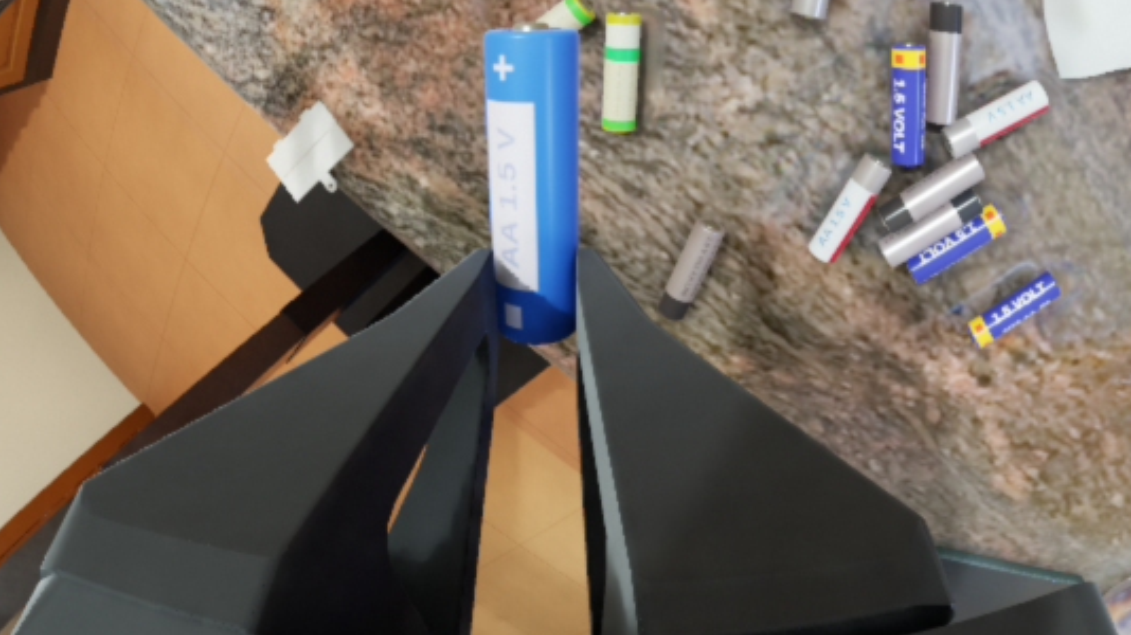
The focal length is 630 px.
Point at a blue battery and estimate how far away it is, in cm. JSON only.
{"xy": [515, 73], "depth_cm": 8.6}
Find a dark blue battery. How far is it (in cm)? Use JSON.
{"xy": [903, 75], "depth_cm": 22.2}
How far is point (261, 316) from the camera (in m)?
1.644
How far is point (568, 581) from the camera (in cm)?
176.1
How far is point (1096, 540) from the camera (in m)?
0.291
